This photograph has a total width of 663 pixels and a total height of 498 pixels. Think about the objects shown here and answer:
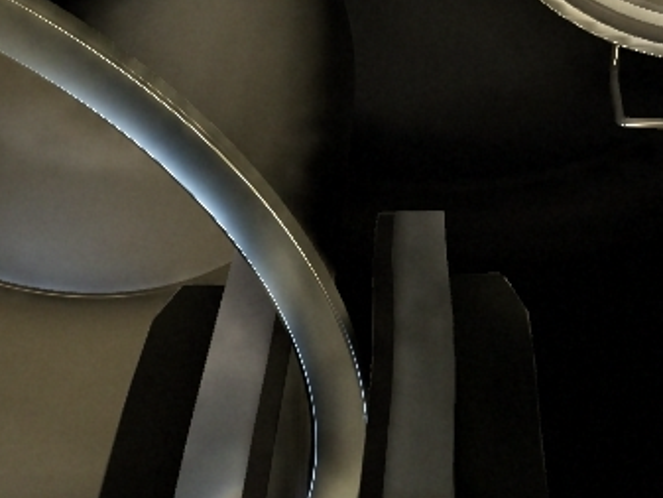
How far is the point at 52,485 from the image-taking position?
0.14 metres

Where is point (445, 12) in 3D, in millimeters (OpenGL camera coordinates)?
(23, 48, -205)

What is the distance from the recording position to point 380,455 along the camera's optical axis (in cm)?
7.3

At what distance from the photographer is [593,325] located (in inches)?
8.51

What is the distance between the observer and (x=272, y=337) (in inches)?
3.34

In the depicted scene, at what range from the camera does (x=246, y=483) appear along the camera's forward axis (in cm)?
7.3

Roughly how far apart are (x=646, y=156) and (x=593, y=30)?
66mm

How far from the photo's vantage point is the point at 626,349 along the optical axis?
0.686 feet

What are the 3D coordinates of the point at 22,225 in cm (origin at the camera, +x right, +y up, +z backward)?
(-4.8, 0.4, -16.2)

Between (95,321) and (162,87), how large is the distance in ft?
0.34

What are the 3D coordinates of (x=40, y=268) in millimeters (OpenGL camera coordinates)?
(-47, -3, -168)

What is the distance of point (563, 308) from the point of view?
221mm

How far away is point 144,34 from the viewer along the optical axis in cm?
8.1

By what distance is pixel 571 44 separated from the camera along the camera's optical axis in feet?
0.68

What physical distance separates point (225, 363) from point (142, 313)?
3.41 inches

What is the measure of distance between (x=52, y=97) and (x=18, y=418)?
0.152 feet
